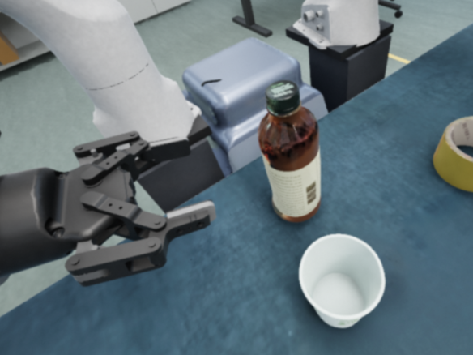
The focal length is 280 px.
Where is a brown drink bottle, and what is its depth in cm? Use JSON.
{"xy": [285, 134], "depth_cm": 25.4}
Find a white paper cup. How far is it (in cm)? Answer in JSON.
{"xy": [359, 284], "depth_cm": 29.7}
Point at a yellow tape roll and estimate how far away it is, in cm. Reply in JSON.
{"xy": [460, 176], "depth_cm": 35.1}
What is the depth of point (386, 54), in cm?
68.6
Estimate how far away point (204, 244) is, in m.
0.371
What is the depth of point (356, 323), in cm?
28.4
